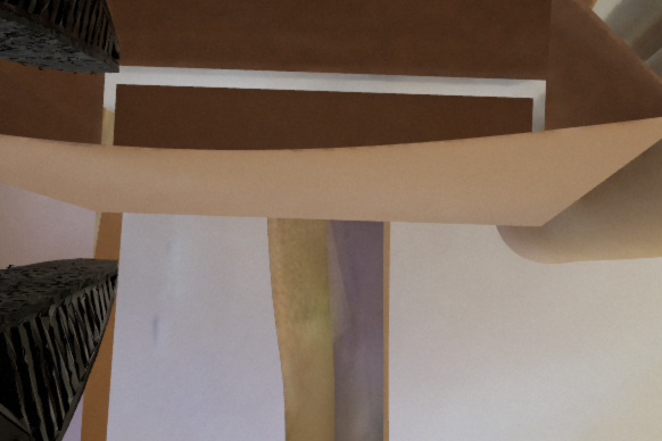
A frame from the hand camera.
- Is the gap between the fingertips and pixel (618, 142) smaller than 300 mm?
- yes
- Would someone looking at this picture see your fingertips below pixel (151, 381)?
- no
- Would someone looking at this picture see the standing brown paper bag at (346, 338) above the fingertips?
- no
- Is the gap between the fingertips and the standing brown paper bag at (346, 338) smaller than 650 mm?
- yes
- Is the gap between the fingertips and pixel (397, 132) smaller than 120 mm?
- no
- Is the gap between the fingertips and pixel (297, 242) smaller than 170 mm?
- no
